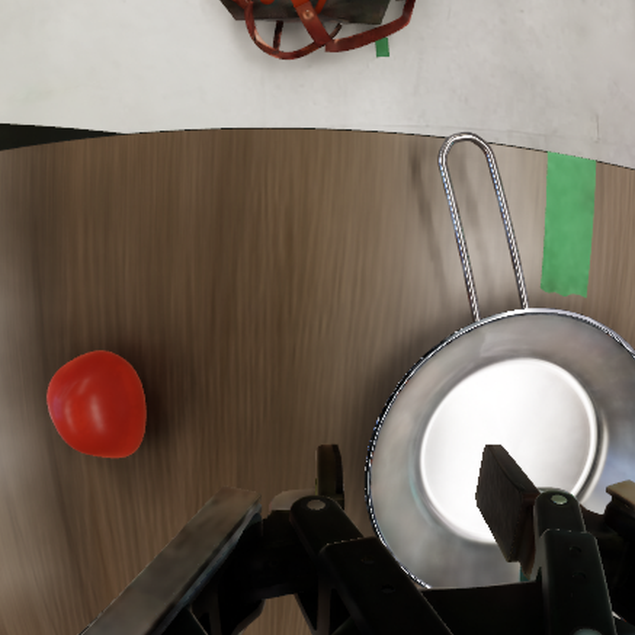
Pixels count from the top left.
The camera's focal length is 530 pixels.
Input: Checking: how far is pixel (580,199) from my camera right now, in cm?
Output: 20.8 cm
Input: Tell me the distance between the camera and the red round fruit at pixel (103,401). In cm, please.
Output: 18.9 cm
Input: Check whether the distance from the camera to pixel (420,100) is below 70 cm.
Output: Nope
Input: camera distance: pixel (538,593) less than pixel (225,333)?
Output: Yep
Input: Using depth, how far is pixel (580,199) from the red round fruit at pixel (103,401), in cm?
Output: 21.2 cm
